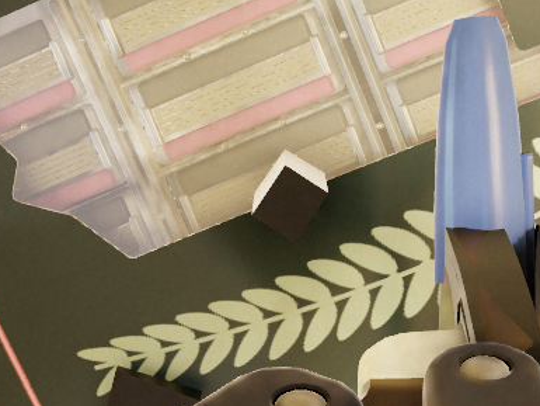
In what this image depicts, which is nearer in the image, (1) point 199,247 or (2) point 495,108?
(2) point 495,108

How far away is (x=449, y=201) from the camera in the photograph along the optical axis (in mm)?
162

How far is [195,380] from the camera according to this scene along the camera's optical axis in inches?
10.26

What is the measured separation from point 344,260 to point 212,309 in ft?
0.09

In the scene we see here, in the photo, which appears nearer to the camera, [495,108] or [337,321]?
[495,108]

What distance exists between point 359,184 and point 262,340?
37 mm

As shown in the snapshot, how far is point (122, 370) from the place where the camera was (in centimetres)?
25.9

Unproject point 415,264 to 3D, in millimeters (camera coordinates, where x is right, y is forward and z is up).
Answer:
(29, 254, -12)

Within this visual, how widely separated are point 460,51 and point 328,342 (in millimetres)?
110

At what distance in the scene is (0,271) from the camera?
0.842ft

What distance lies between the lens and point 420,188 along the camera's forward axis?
0.822 feet

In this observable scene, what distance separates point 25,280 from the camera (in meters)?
0.26

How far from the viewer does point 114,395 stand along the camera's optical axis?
0.852 ft

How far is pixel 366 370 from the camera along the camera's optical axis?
13.6 centimetres

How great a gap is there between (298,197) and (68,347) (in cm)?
6.3

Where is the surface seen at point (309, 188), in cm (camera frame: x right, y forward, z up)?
(0.7, 22.9, 0.2)
